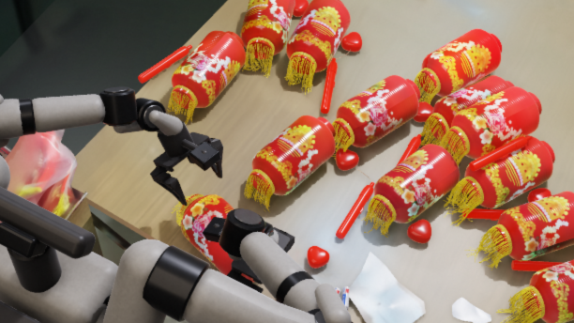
> Depth estimate for the red lantern seen at (559, 290), please. Report lengths in m. Return JSON.
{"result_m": 1.79}
> Ranking pixel (119, 90) and pixel (365, 146) by distance from the camera, which comes out farther? Return JSON.
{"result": "pixel (365, 146)"}
> how far is it pixel (294, 275) to the crumpled white sheet seen at (377, 296)
Report lengths in m. Return JSON.
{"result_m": 0.52}
> Report the depth value at pixel (193, 295). Report lengths in m. Return JSON.
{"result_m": 1.26}
> Which has the lower depth value, pixel (452, 144) or pixel (174, 273)? Return JSON.
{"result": "pixel (174, 273)"}
> Give the depth of the crumpled white sheet seen at (377, 296) relative to the camera. Report lengths in m. Return JSON.
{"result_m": 1.88}
> Estimate the camera's range to pixel (376, 315). Report lengths in m. Return JSON.
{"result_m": 1.85}
> Does pixel (294, 275) lie beyond 0.8 metres of the camera? Return JSON.
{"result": true}
